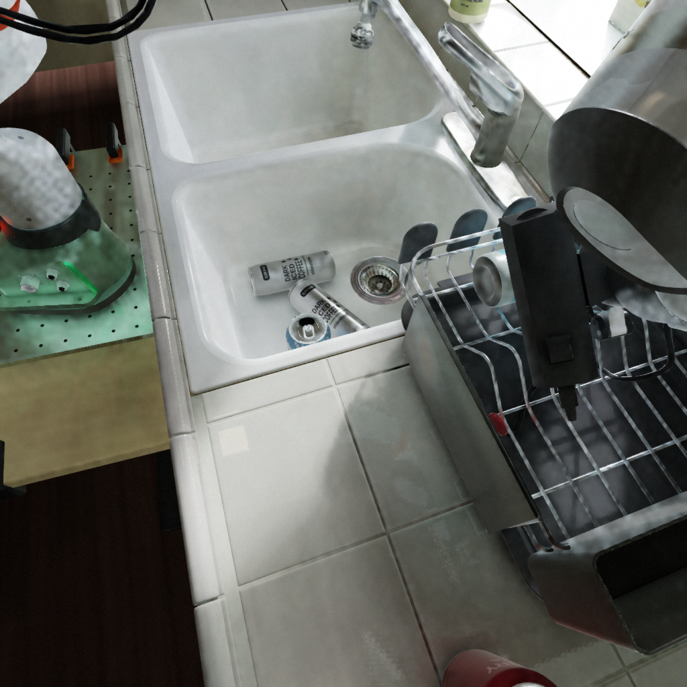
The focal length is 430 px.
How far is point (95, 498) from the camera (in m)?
1.292
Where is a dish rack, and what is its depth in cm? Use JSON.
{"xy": [425, 355], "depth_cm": 44.0}
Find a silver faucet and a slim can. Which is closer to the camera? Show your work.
Silver faucet: at (493, 144), depth: about 63.9 cm
Slim can: at (295, 268), depth: about 76.5 cm
Comparison: 63.9 < 76.5
Answer: silver faucet
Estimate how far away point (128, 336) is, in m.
0.723
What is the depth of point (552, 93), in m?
0.648
